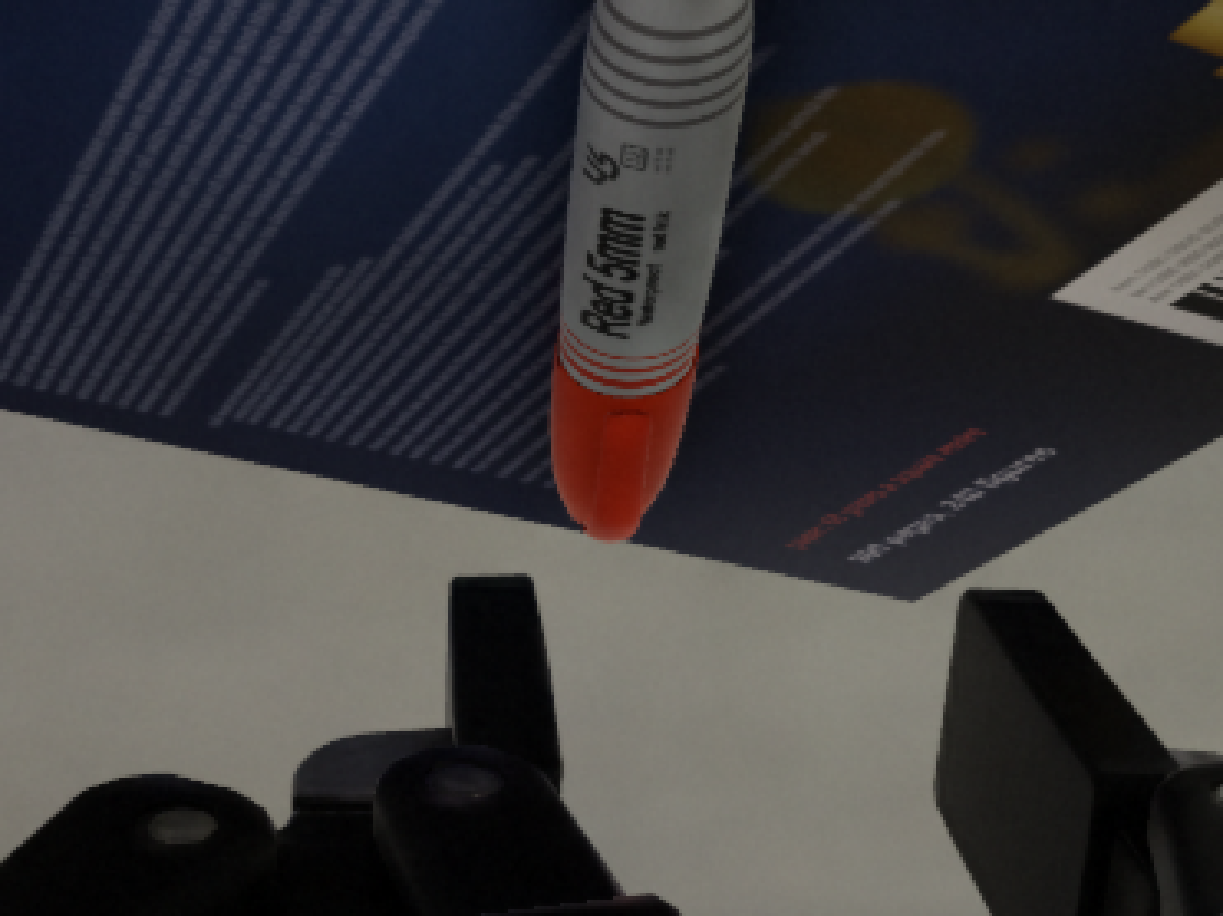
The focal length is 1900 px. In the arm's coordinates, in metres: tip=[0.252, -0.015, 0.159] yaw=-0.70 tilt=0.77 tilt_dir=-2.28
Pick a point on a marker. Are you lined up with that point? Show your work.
Marker: pixel (651, 219)
Where the gripper would land if it went straight down: above the picture
Error right in the picture ≈ 0.001 m
Error up in the picture ≈ -0.045 m
Picture right, in the arm's axes = (cos(yaw), sin(yaw)) = (cos(-0.70), sin(-0.70)) = (0.765, -0.644)
Picture up, in the arm's axes = (-sin(yaw), cos(yaw)) = (0.644, 0.765)
Move = error right × picture right + error up × picture up = 0.001 × (0.765, -0.644) + (-0.045) × (0.644, 0.765) = (-0.028, -0.035) m
New position = tip + move = (0.252, -0.015) + (-0.028, -0.035) = (0.224, -0.050) m
Distance to move = √((-0.028)² + (-0.035)²) = 0.045 m
Lined up (within 0.02 m)? 0.045 ≥ 0.02, so no
